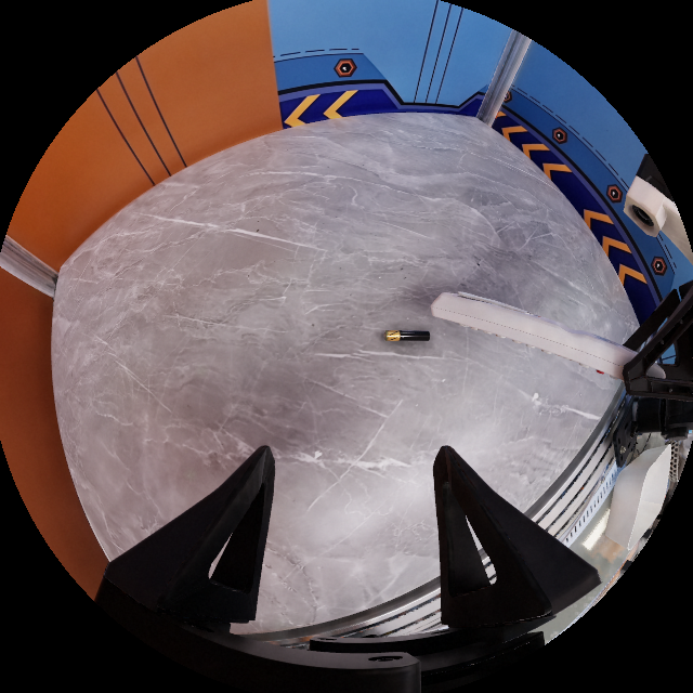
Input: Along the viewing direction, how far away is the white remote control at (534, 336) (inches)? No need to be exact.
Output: Roughly 5 in.
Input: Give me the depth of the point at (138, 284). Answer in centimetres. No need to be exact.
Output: 24 cm, roughly.
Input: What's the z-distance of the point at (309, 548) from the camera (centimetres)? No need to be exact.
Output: About 18 cm.
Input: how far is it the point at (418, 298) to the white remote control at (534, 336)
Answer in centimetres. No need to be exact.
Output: The distance is about 14 cm.
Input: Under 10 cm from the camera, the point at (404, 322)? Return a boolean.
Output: false
